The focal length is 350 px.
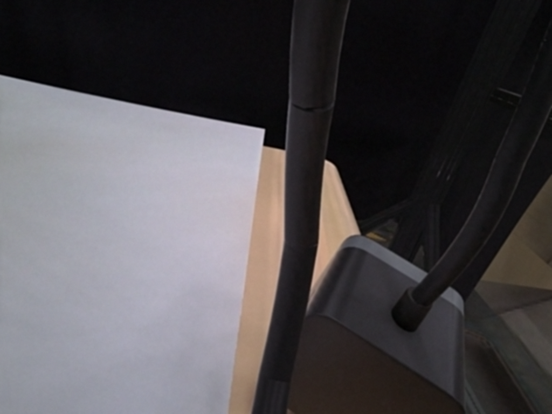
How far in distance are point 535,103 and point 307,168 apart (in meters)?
0.069

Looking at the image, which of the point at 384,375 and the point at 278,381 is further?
the point at 384,375

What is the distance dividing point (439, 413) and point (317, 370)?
0.135 ft

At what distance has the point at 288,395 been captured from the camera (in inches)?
2.87

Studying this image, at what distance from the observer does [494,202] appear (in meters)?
0.097

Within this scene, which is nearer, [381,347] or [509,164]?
[509,164]

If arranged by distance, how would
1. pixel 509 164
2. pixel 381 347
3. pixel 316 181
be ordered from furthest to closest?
pixel 381 347, pixel 509 164, pixel 316 181

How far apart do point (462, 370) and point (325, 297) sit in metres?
0.053

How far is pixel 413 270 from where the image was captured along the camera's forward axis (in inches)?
6.06

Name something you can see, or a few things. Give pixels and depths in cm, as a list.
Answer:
- black power cord (305,136): 5.8 cm

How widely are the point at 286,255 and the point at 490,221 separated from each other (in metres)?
0.064

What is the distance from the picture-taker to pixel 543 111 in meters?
0.089

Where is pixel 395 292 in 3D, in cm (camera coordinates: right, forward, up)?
(4.6, 13.8, -3.3)

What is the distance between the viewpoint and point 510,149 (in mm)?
94

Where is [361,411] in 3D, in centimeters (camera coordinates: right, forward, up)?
(3.1, 13.0, -7.5)

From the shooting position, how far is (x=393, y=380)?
11.7 cm

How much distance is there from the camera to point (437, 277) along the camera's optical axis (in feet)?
0.366

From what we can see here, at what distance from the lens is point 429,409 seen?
0.381 ft
